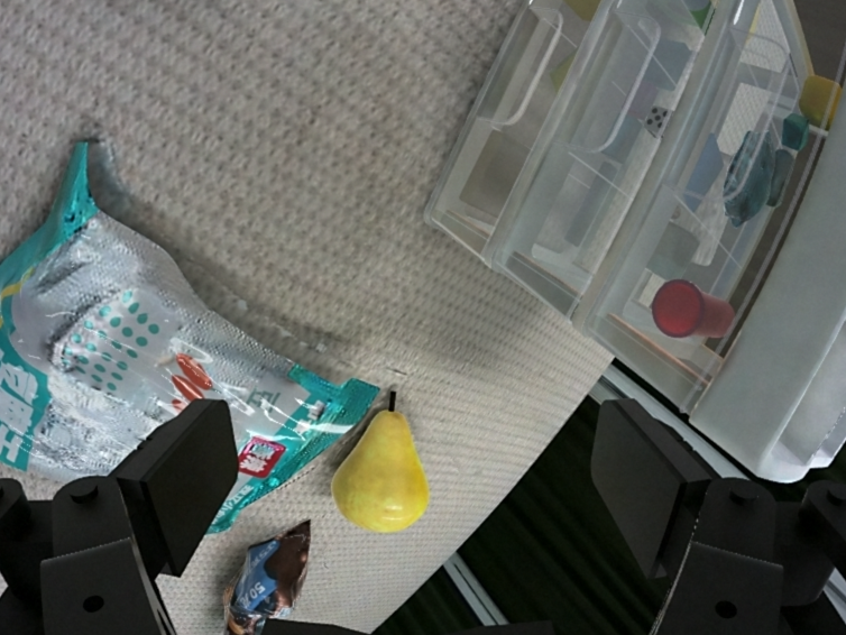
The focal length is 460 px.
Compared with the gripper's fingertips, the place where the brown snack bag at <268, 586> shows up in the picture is lower.
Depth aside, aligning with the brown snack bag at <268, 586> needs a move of 4.5 in left and 8.7 in down.
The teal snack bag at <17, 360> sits 5.8 in from the camera.
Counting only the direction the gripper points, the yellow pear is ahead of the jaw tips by 6.6 in.
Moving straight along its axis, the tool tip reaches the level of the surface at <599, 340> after 2.9 in.
